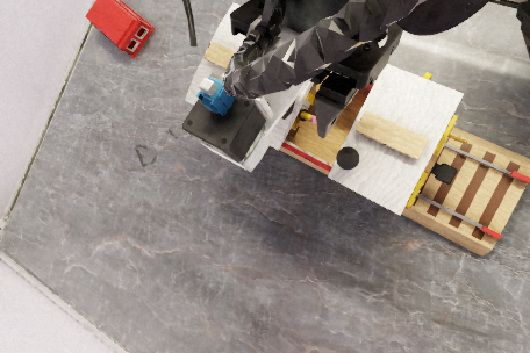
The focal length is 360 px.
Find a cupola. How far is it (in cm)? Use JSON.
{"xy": [126, 26], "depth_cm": 60.2}
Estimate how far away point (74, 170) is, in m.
0.66
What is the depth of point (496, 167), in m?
0.42
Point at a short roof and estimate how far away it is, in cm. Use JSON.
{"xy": [389, 117], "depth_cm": 32.1}
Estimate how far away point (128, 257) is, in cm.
60.4
